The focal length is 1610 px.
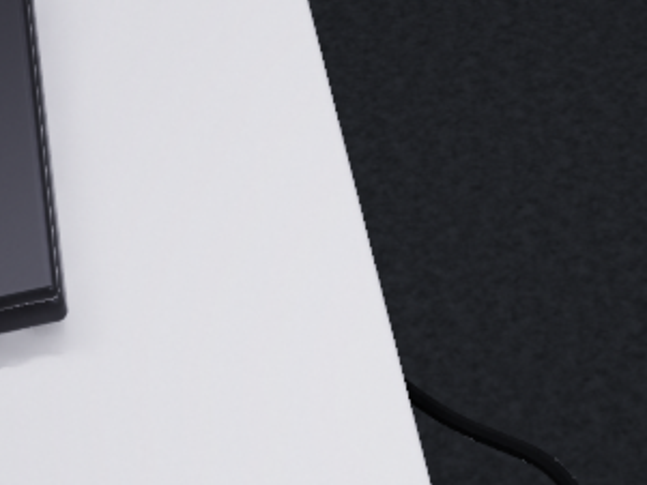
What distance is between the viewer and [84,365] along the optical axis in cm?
51.7

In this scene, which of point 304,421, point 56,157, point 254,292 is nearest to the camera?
point 304,421

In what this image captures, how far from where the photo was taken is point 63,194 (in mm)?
564

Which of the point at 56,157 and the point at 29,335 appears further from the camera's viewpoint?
the point at 56,157

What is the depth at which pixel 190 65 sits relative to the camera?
1.956 ft

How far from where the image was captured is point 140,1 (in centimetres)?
62.1

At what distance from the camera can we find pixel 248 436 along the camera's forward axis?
493 millimetres

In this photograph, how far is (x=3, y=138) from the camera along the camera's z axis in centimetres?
55.7

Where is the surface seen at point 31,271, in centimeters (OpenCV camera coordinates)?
(-9.2, 0.9, 51.9)

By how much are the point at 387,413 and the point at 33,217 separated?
13.5cm

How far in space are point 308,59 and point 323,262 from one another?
9.5 centimetres

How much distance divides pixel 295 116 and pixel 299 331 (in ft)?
0.307

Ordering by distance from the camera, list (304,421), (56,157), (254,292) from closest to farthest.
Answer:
(304,421), (254,292), (56,157)

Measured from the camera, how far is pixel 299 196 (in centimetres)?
55.1

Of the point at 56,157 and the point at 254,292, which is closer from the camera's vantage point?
the point at 254,292

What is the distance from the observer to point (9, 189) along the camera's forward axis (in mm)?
542

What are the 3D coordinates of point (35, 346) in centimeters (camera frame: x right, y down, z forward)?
(-9.2, 3.4, 52.5)

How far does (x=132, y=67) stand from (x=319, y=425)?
174mm

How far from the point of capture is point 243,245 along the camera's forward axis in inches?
21.28

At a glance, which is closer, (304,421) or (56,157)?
(304,421)

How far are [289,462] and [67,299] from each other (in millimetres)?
100

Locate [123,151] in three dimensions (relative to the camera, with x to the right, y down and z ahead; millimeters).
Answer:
(-70, -32, 573)

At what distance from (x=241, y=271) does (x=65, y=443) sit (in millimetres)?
81
